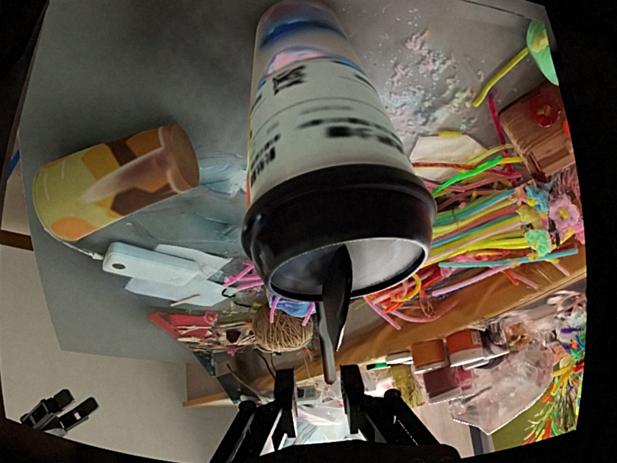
Compare the depth of the surface at (x=446, y=345) and the black lid at (x=302, y=220). Which is farther?

the surface at (x=446, y=345)

What's the distance to the paper cup at (x=112, y=186) from the camera position in centimetres?

27.1 cm

Which is the closer of the two, the dark maroon paint jar at (x=444, y=377) or the surface at (x=484, y=458)?

the surface at (x=484, y=458)

Taking the surface at (x=269, y=87) as the reference, how far behind it is the surface at (x=176, y=413) in depth in centimetres?

156.9 cm

Which one is more in the foreground, the surface at (x=295, y=280) or the surface at (x=35, y=390)?

the surface at (x=295, y=280)

Judging from the image, how far is the paper cup at (x=112, y=186) from the surface at (x=269, y=87) in centimetres?

17.9 cm

Now find how far the dark maroon paint jar at (x=444, y=377) is from the black lid at (x=302, y=220). In centimetres, please.

56.9 cm

